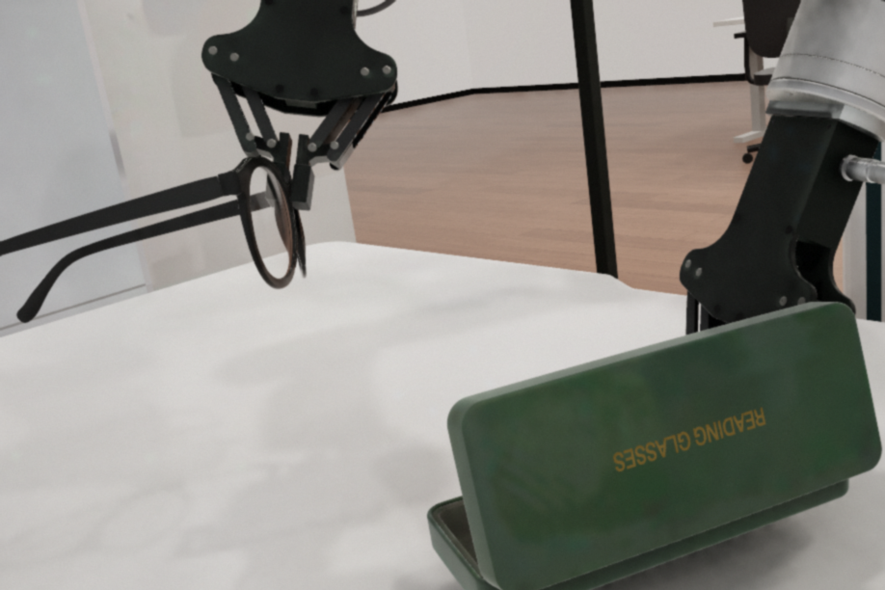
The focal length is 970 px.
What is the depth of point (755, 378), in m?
0.35
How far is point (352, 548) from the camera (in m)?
0.43
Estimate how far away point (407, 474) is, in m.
0.49
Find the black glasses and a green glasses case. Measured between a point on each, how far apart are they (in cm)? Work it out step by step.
Black glasses: pixel (282, 234), depth ~ 42.2 cm
Green glasses case: pixel (735, 451), depth ~ 34.2 cm
Difference across the image ~ 19.6 cm
Depth difference = 42.2 - 34.2 = 8.0 cm
Total distance = sqrt(difference across the image**2 + depth difference**2) = sqrt(19.6**2 + 8.0**2) = 21.2 cm
